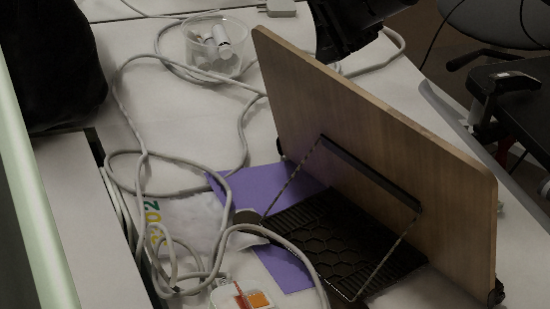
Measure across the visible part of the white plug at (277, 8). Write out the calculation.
True size: about 7.5 cm
Endpoints: (256, 8), (296, 8)
Size in pixels = 296 - 256 = 40 px
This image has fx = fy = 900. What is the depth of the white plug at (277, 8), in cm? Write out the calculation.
Depth = focal length * true size / size in pixels = 900 * 7.5 / 40 = 168.8 cm
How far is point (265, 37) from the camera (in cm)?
115.2
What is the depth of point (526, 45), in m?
2.185
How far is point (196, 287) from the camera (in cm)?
110.8
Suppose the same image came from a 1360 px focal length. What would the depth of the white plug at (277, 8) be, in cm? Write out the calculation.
Depth = focal length * true size / size in pixels = 1360 * 7.5 / 40 = 255.0 cm
